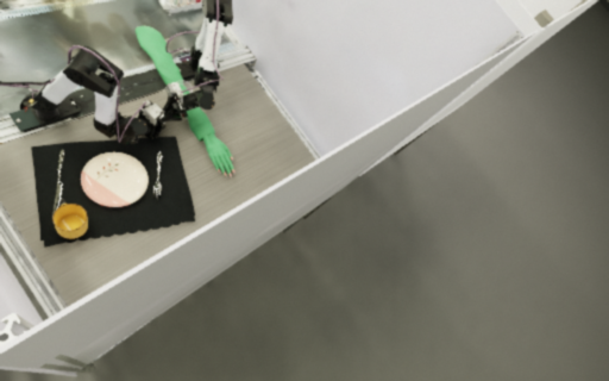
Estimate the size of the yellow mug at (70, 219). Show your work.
Actual size ≈ 10.5 cm
Opposite edges: (63, 236), (78, 204)
Size in the image = √((78 − 63)² + (236 − 204)²) = 35 px
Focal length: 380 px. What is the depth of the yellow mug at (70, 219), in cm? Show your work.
Depth = focal length × actual size / size in the image = 380 × 10.5 / 35 = 114.0 cm
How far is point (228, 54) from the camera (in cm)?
179.0
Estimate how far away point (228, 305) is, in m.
2.08
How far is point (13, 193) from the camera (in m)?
1.19
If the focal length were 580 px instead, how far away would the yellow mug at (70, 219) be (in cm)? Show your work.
Depth = focal length × actual size / size in the image = 580 × 10.5 / 35 = 174.0 cm
